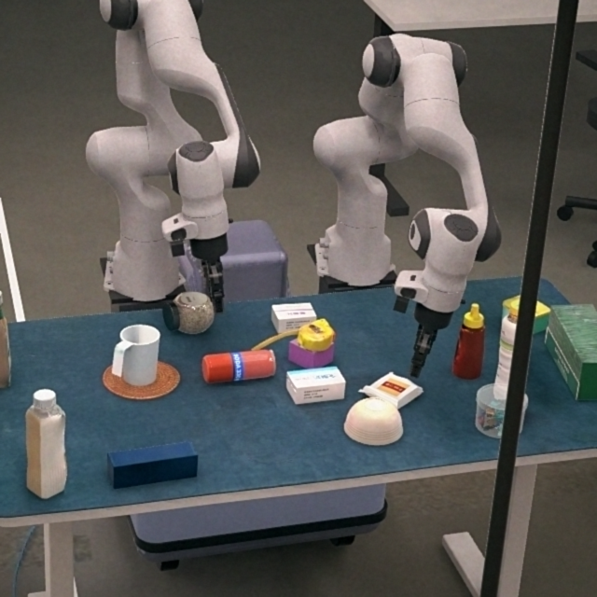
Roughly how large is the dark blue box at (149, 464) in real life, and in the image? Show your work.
True size ≈ 16.8 cm
Opposite edges: (107, 471), (197, 458)
Size in the image = √((197 − 107)² + (471 − 458)²) = 91 px
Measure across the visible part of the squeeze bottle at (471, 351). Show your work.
True size ≈ 6.1 cm
Opposite edges: (455, 349), (484, 353)
Size in the image = √((484 − 455)² + (353 − 349)²) = 29 px
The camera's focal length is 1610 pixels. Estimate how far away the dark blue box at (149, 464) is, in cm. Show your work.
Distance from the camera = focal length × true size / size in the image = 1610 × 16.8 / 91 = 297.2 cm
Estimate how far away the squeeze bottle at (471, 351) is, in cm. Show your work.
Distance from the camera = focal length × true size / size in the image = 1610 × 6.1 / 29 = 338.7 cm
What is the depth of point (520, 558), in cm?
371.0
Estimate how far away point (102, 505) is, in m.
2.931
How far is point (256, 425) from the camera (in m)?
3.188
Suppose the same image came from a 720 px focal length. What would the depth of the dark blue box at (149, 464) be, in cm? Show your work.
Distance from the camera = focal length × true size / size in the image = 720 × 16.8 / 91 = 132.9 cm
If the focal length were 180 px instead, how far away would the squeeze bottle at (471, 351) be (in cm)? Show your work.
Distance from the camera = focal length × true size / size in the image = 180 × 6.1 / 29 = 37.9 cm
